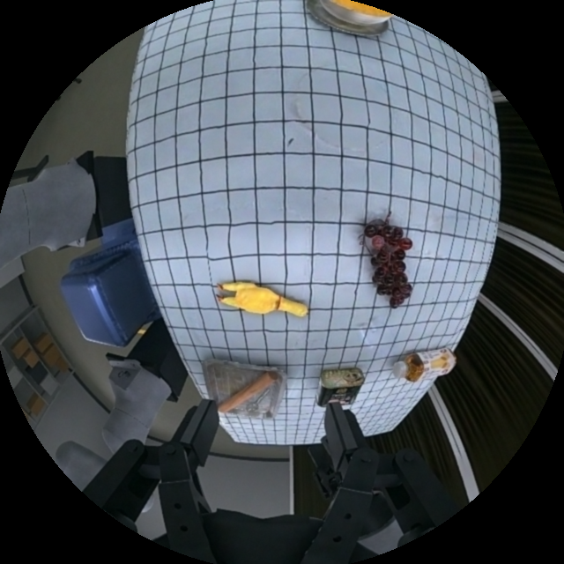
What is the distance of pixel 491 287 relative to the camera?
1.824ft

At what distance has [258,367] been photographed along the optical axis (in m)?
0.366

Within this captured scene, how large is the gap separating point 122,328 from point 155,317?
15.5cm

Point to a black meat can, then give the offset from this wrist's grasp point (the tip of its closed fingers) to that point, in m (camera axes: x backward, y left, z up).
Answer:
(333, 386), offset (-0.257, -0.110, -0.133)

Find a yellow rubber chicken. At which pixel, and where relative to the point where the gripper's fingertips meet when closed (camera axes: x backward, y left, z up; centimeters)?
[247,300], offset (-18.2, 4.3, 5.1)

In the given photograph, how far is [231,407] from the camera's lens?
43.1 centimetres

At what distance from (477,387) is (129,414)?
1188mm

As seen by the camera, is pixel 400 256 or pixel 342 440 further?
pixel 400 256

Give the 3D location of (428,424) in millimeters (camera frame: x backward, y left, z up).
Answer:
(-535, -628, -610)

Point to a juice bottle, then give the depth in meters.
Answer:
(418, 363), 0.341 meters

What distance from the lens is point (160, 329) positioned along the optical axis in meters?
0.559

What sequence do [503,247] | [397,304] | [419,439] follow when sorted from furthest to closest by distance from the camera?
[419,439] > [503,247] > [397,304]

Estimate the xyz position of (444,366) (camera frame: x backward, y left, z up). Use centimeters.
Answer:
(-33.1, -38.3, -19.8)

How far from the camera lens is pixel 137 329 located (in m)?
0.413

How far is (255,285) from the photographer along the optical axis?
0.293m

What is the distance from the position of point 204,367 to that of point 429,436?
91.3 cm

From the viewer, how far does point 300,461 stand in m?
0.801

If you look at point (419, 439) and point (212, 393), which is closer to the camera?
point (212, 393)

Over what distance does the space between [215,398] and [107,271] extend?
40.7 centimetres

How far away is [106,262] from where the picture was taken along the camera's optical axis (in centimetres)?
33.5
